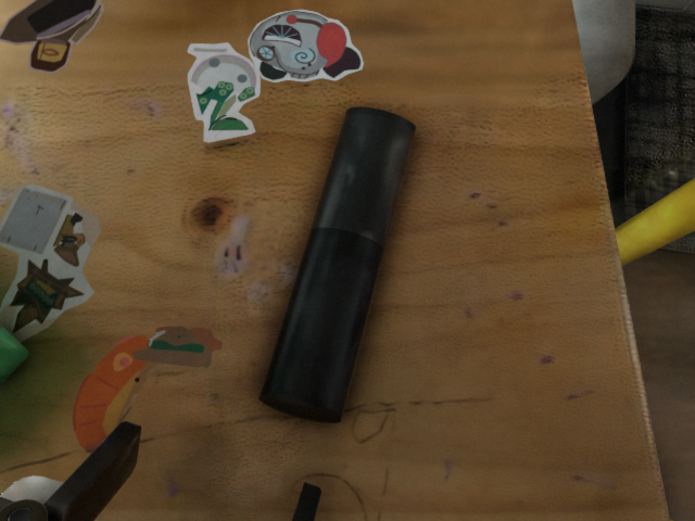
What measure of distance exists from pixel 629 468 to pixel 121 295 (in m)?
0.245

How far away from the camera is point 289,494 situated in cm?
20.8

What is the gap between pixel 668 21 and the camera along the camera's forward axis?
1428 millimetres

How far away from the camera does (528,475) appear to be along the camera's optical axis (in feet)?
0.696

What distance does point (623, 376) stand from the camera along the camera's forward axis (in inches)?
8.85

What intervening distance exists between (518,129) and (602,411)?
0.147m

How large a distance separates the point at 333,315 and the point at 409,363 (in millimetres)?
44

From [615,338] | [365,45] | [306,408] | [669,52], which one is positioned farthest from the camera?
[669,52]

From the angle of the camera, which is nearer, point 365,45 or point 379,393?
point 379,393

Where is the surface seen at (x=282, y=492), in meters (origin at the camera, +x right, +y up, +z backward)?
(-0.028, -0.100, -0.208)

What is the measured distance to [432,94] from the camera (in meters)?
0.264

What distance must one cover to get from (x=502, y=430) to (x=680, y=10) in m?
1.737

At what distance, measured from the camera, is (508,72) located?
0.269 metres

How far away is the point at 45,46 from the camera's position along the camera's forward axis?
266 mm

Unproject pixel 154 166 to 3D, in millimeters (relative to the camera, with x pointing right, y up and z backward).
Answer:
(-99, 48, -248)

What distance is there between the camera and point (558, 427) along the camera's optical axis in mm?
218

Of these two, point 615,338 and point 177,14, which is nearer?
point 615,338
